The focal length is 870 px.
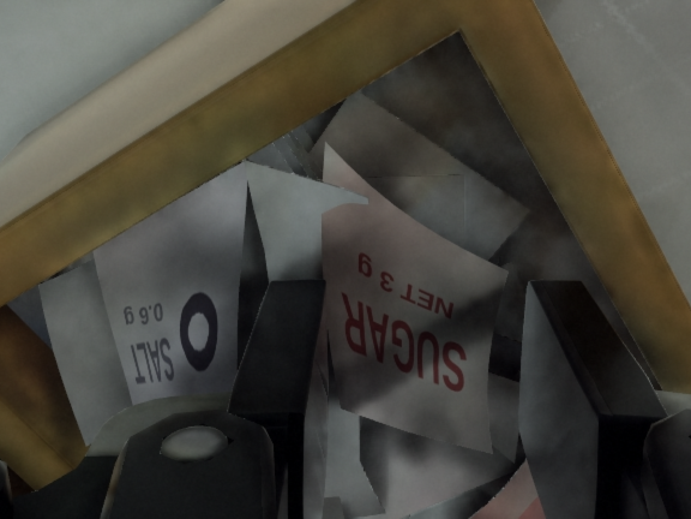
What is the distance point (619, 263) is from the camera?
0.101m

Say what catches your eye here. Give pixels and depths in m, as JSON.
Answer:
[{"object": "small packet", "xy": [294, 251], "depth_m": 0.107}, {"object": "sugar packet", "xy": [402, 379], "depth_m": 0.114}]

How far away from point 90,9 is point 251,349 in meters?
0.087

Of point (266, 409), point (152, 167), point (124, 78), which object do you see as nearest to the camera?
point (266, 409)

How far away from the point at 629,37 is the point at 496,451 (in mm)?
75

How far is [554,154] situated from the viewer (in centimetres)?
9.5

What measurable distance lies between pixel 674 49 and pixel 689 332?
0.216ft

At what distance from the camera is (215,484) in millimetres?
61

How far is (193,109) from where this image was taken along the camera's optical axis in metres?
0.094

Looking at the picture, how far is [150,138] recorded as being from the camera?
0.314 ft

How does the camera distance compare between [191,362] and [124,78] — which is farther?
[124,78]

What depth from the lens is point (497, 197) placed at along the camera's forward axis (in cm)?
12.1

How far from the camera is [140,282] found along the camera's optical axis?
0.107 metres

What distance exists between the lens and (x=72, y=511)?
2.66 inches

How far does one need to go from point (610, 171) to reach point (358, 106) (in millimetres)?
37

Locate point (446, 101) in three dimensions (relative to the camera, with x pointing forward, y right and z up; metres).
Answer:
(0.122, 0.014, 0.022)

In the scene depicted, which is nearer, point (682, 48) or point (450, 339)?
point (450, 339)

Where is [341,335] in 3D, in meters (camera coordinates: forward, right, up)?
(0.111, -0.001, -0.010)
